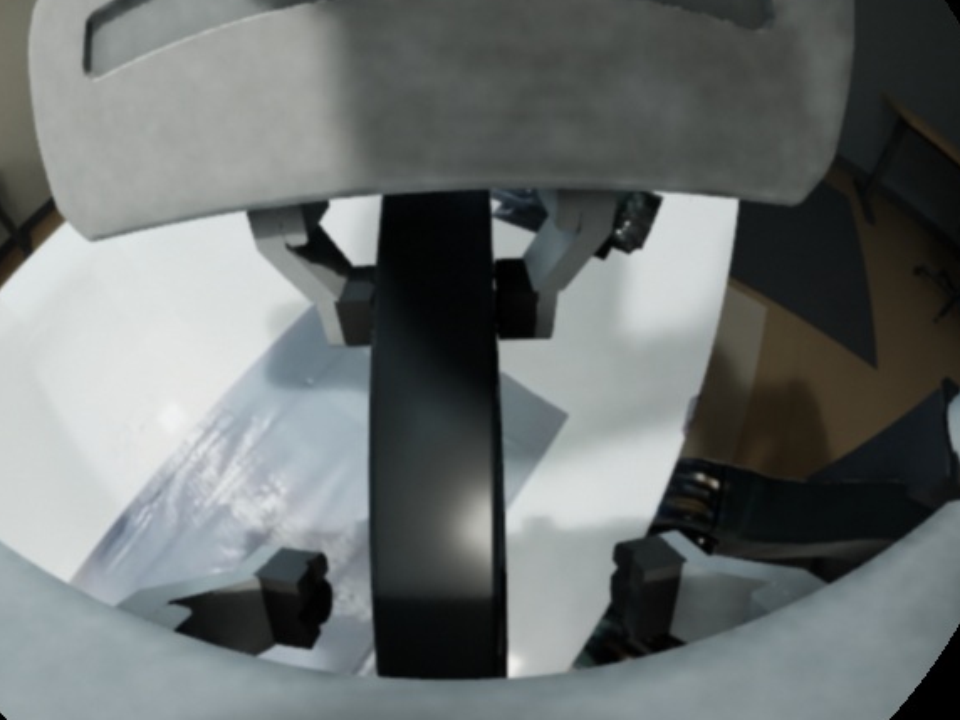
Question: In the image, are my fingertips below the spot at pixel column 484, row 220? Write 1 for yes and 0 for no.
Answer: 1

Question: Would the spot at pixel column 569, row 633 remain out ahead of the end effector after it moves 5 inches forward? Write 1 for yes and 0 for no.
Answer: 0

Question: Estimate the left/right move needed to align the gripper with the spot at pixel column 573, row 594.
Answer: 2.0 inches right

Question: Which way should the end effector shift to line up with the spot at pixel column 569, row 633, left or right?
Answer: Right

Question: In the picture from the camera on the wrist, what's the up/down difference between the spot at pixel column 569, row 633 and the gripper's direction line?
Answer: 3.3 inches down

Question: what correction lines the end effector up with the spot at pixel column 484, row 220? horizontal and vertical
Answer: 0.1 inches right and 3.4 inches up

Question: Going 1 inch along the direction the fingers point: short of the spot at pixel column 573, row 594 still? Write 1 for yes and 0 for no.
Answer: 1

